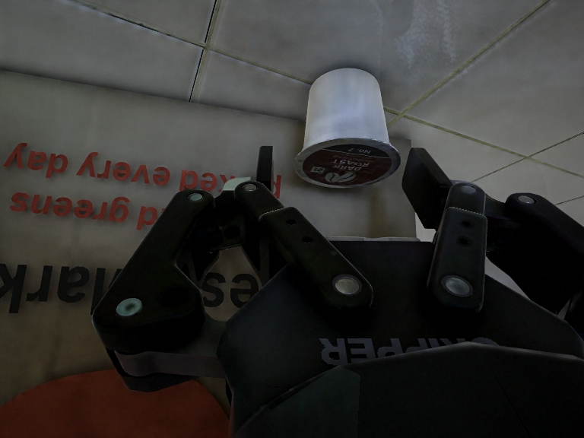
How far must I push the gripper forward so the fingertips line up with point (68, 108)? Roughly is fine. Tell me briefly.
Answer: Along the gripper's pointing direction, point (68, 108) lies ahead of the fingertips by 2 cm.
Check whether point (376, 94) sits less than 1.8 cm away from the jaw tips.
Answer: no
How far away from the viewer does point (299, 194) sit? Roughly is fine. Tell me briefly.
Answer: Along the camera's viewing axis, point (299, 194) is 19 cm out.
Point (68, 108), left of the hand or right of it? Tell me briefly.
Answer: Horizontally, point (68, 108) is offset from the gripper to the left.
